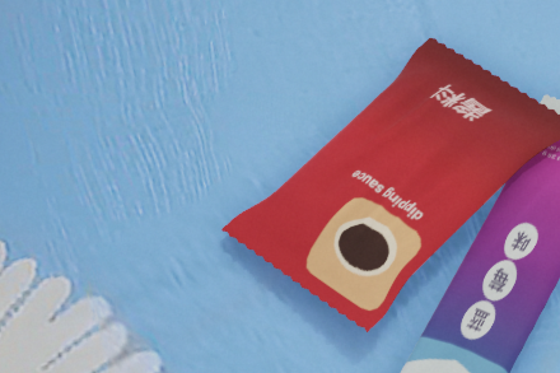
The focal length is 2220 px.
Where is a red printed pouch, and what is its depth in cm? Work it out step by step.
Pixel: (337, 204)
Edge pixels: (294, 281), (499, 77)
Size in pixels = sqrt((499 - 294)^2 + (281 - 77)^2) = 289 px
Real size: about 9.9 cm
Distance = focal length * real size / size in pixels = 2220 * 9.9 / 289 = 76.0 cm
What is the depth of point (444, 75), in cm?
73.7
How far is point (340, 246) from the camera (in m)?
0.698
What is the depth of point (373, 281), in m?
0.691
